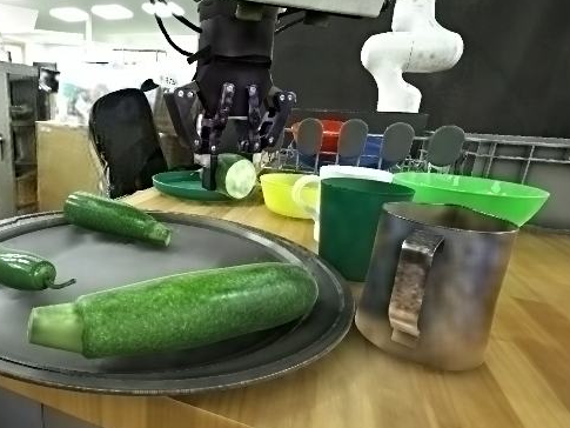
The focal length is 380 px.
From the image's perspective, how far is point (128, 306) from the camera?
0.588 feet

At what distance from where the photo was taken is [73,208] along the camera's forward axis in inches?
14.39

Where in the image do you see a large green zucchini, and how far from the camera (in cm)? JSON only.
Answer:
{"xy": [228, 312], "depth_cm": 21.2}

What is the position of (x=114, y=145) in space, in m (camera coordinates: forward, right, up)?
(1.335, -0.672, 0.268)

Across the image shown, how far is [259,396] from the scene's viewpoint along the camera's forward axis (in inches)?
7.76

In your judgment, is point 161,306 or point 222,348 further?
point 222,348

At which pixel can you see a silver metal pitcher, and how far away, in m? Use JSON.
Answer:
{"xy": [415, 318], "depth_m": 0.227}

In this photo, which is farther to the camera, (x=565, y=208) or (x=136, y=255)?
(x=565, y=208)

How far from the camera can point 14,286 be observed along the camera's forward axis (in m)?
0.22

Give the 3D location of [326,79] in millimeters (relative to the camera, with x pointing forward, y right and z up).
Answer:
(1623, 111, 531)

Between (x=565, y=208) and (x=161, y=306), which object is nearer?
(x=161, y=306)

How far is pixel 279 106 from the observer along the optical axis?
0.41m

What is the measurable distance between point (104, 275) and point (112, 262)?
0.03 meters

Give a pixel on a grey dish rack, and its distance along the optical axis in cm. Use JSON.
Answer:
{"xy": [444, 148], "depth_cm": 63.7}

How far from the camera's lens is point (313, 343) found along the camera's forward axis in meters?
0.23

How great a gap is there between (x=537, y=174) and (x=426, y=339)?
1.561 feet

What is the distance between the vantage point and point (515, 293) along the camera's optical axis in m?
0.41

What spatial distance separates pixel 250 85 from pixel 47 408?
0.32 meters

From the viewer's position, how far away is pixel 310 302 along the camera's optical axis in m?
0.26

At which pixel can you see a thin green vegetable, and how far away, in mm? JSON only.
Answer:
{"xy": [41, 274], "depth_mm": 222}

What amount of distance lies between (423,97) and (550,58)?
35.4cm
